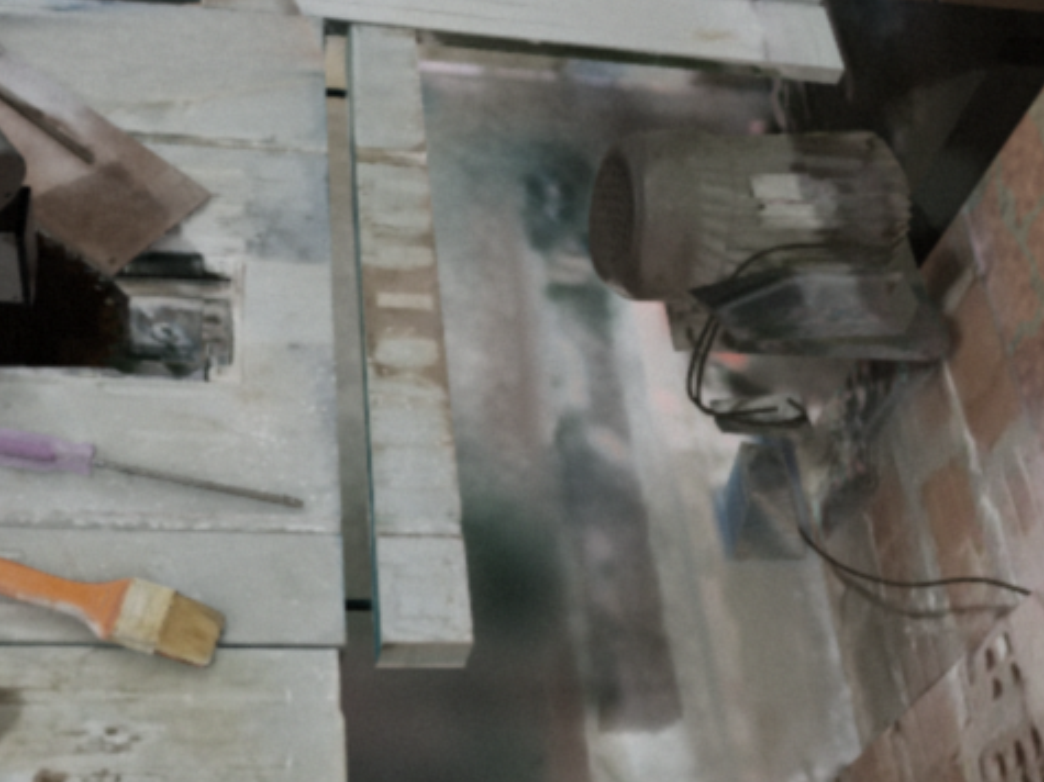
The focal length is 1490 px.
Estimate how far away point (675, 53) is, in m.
1.41
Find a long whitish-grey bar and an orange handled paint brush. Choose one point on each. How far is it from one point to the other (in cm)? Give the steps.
Long whitish-grey bar: pixel (405, 598), depth ≈ 99.9 cm
Orange handled paint brush: pixel (124, 611), depth ≈ 94.7 cm
Difference across the image ≈ 17.7 cm
Depth difference = 99.9 − 94.7 = 5.2 cm
Straight-line distance = √(difference across the image² + depth difference²) = √(17.7² + 5.2²) = 18.4 cm
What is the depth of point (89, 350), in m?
1.17
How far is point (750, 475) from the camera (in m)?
1.80
